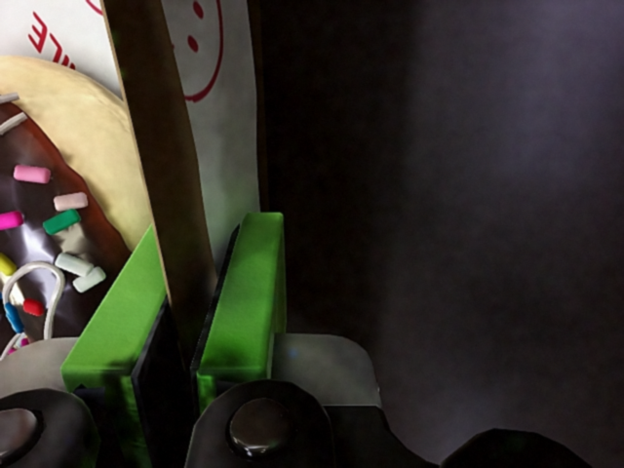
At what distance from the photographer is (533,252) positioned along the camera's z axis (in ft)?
0.27

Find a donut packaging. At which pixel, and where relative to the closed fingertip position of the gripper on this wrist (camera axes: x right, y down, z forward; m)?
(220, 110), offset (0.002, -0.022, -0.022)

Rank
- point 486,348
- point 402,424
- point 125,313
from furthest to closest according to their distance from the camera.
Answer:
point 402,424
point 486,348
point 125,313

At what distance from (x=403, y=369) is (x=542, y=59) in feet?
0.25

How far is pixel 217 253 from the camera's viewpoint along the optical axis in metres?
0.06

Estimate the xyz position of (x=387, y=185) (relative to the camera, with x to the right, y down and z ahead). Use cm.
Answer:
(1.6, -1.0, 9.4)

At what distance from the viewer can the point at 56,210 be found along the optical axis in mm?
71

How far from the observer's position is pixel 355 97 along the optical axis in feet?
0.30

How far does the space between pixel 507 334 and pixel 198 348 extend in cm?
7.0

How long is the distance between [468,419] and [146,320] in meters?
0.09

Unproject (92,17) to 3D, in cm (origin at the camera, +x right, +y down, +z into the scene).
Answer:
(-4.0, -3.9, 8.1)

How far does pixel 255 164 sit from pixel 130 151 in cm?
2.4

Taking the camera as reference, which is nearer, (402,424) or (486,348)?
(486,348)

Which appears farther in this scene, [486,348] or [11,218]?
[486,348]

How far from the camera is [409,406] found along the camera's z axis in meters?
0.12

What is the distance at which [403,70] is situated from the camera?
3.26 inches

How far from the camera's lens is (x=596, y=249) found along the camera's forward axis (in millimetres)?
76

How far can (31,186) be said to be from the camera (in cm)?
7.1
